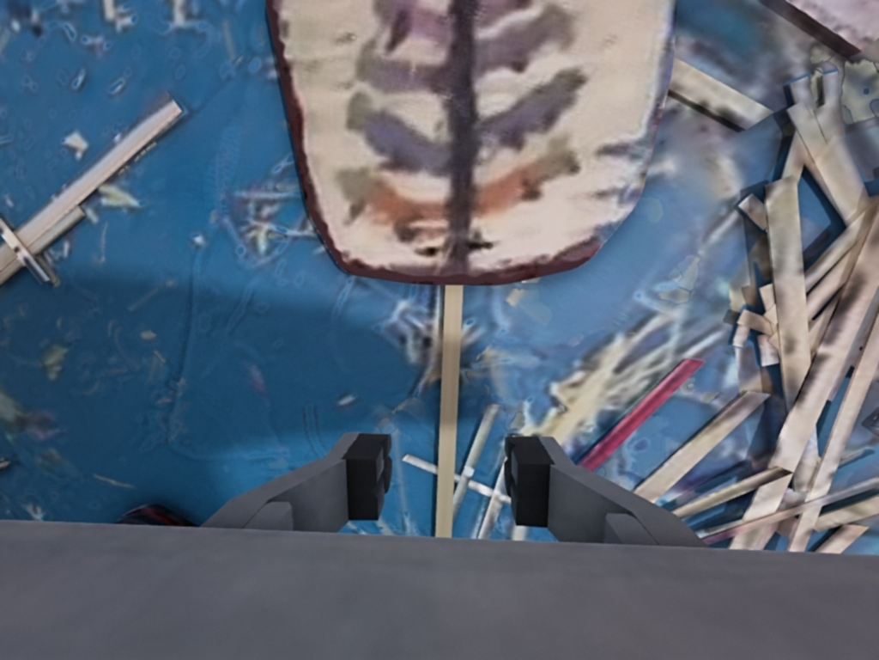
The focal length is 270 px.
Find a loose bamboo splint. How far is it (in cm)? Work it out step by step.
Location: (793, 332)
Endpoints: (779, 179), (796, 396)
Apparent size = √((796 − 779)² + (396 − 179)²) = 218 px
Actual size ≈ 9.9 cm
Depth = focal length × actual size / apparent size = 270 × 9.9 / 218 = 12.3 cm
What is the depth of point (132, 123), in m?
0.128
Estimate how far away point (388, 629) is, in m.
0.026
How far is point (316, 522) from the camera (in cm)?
6.4
